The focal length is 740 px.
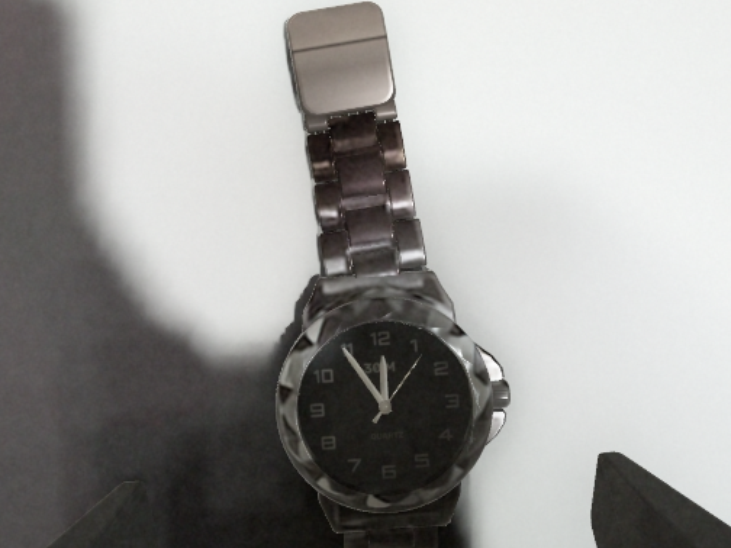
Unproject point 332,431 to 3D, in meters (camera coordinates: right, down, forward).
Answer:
(-0.006, 0.031, 0.145)

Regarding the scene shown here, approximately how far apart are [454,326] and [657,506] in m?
0.060

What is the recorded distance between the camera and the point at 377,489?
14.6 centimetres

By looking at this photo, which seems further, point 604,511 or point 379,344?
point 379,344

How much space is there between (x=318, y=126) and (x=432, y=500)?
76mm

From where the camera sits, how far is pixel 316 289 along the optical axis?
145mm

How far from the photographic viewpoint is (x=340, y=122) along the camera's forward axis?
5.73 inches

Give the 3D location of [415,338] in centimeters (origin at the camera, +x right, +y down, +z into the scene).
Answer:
(1.0, 1.2, 14.4)

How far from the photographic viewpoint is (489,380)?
5.66 inches

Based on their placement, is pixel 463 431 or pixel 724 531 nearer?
pixel 724 531

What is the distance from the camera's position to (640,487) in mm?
93

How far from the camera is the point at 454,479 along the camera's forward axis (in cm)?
14.3

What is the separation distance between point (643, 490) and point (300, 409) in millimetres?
70

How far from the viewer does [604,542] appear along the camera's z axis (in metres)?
0.107

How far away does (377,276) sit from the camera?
5.76 inches
